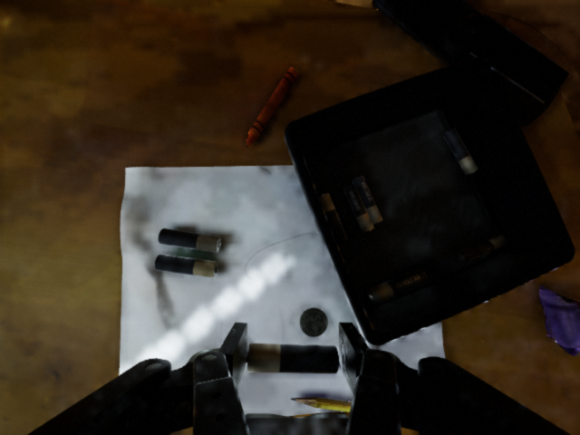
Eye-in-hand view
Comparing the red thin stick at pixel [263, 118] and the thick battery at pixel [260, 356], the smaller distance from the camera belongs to the thick battery.
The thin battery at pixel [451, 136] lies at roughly 23.0 centimeters from the camera.
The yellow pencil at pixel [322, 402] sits 21.2 centimeters from the camera.
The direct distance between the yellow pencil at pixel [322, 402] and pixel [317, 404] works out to 0.4 centimeters.
